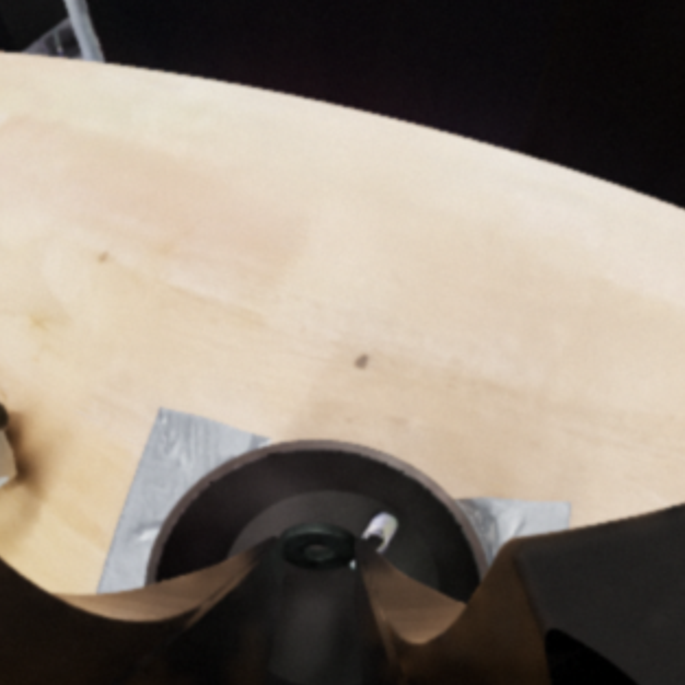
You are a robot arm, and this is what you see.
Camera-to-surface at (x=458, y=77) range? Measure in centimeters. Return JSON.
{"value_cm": 44.9}
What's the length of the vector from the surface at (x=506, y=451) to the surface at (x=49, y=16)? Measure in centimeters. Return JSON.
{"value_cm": 181.0}
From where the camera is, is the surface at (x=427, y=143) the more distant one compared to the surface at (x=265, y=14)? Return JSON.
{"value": false}
